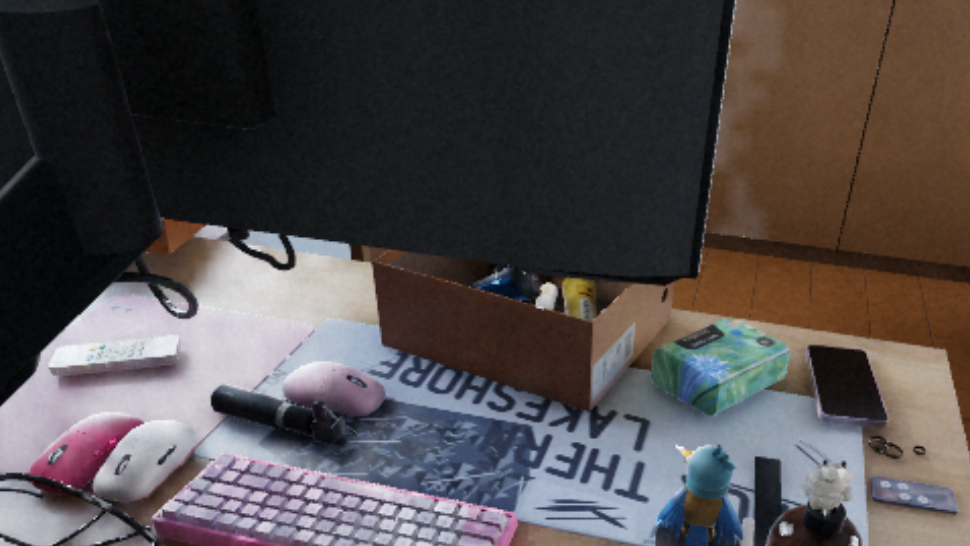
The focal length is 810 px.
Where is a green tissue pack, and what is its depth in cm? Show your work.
Location: (703, 364)
Endpoints: (665, 390), (778, 341)
Size in pixels = sqrt((778 - 665)^2 + (390 - 341)^2) = 123 px
True size ≈ 15.3 cm
Distance = focal length * true size / size in pixels = 810 * 15.3 / 123 = 100.8 cm
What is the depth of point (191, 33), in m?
0.420
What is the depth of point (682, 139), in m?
0.456
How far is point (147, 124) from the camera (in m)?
0.483
